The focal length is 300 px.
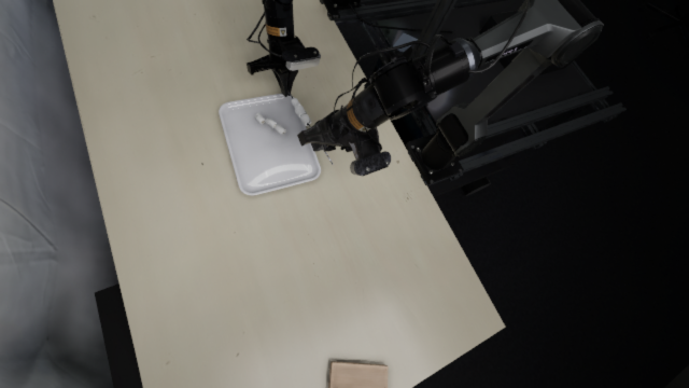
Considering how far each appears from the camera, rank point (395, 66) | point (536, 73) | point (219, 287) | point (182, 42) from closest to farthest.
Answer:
1. point (395, 66)
2. point (536, 73)
3. point (219, 287)
4. point (182, 42)

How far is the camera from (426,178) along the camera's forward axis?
2.542 feet

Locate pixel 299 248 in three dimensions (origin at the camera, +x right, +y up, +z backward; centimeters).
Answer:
(-9.8, -11.9, -66.6)

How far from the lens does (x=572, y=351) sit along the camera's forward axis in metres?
1.478

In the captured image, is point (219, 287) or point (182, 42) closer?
point (219, 287)

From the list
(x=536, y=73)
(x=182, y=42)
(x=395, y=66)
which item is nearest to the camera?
(x=395, y=66)

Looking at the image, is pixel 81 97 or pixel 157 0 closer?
pixel 81 97

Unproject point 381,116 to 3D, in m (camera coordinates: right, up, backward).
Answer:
(0.052, 0.108, -0.427)

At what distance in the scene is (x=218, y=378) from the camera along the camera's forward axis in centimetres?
55.1

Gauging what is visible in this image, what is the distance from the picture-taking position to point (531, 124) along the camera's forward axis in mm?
976

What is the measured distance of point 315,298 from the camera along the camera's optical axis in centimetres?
63.5

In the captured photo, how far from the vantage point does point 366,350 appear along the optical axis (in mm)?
615

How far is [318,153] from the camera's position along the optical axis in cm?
76.3

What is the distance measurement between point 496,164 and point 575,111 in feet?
1.315

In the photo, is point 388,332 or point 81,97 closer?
point 388,332

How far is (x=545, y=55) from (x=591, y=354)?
1.723 meters

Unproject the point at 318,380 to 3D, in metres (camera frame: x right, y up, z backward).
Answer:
(-0.050, -0.355, -0.580)

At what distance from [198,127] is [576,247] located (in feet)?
6.468

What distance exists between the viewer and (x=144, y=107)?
2.364 ft

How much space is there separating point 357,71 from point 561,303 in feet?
5.130

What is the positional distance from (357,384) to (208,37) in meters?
0.917

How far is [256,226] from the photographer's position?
2.185 ft

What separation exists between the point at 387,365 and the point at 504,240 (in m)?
1.300
